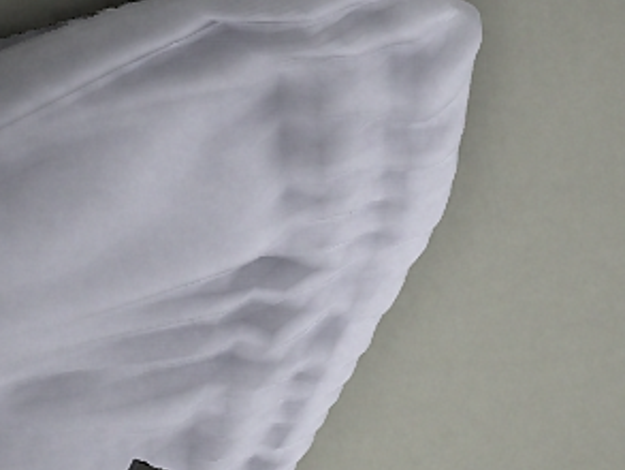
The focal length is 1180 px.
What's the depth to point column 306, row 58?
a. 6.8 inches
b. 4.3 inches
a.
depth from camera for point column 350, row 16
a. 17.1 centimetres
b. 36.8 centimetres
a.
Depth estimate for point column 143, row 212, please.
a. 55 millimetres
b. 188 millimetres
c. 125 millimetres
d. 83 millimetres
b.
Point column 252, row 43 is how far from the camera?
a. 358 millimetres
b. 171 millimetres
b.
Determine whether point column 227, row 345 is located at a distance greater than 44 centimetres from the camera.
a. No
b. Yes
a.
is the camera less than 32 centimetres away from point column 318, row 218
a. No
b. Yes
b.
